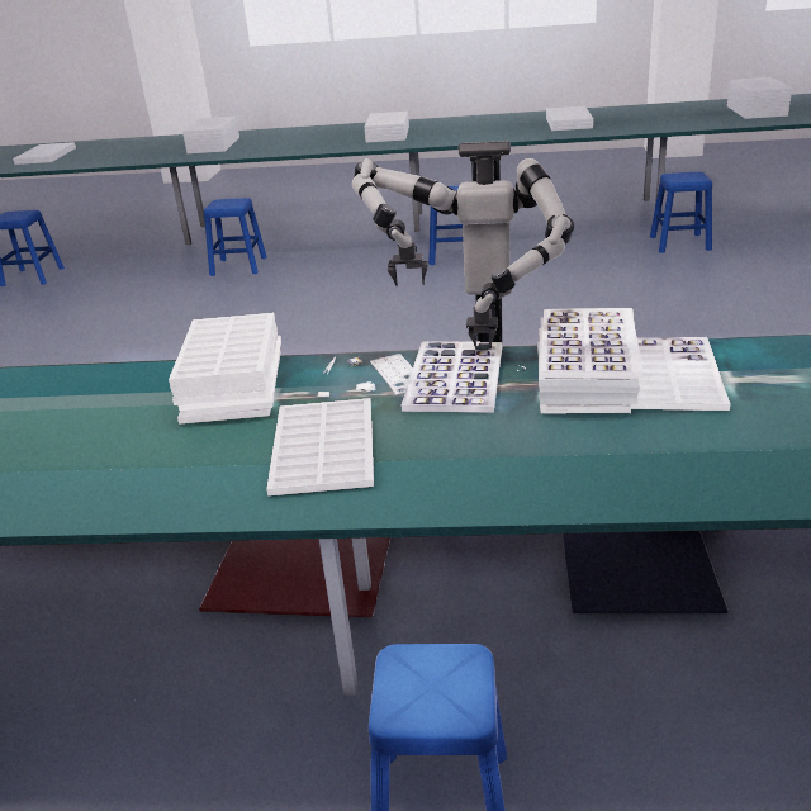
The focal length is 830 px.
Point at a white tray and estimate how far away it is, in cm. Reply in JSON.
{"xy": [344, 441], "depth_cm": 238.8}
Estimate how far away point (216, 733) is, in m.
2.366
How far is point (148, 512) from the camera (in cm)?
218.5
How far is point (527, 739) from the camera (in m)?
2.266
